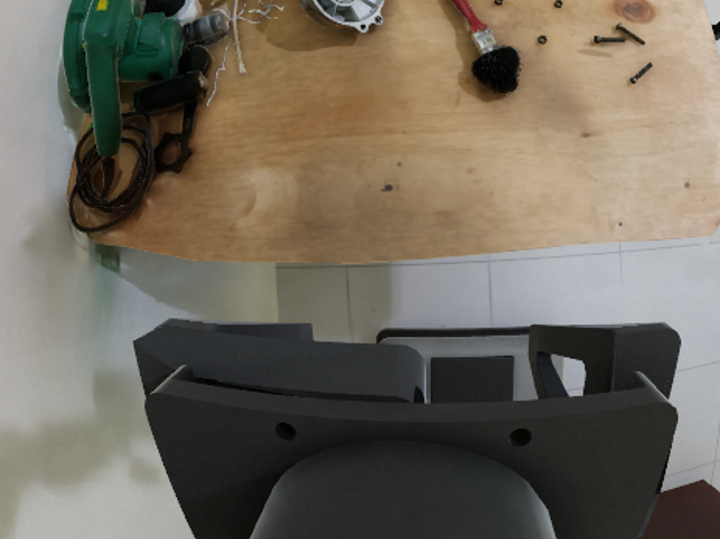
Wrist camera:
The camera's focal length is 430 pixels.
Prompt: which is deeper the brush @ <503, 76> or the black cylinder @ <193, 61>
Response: black cylinder

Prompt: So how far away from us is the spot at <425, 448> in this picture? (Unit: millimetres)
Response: 67

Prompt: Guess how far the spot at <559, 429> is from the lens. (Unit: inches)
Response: 2.5

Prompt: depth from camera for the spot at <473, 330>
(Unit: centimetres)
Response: 108.7

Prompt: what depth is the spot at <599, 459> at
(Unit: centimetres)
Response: 6.5

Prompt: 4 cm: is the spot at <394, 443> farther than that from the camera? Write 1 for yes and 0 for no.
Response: 1

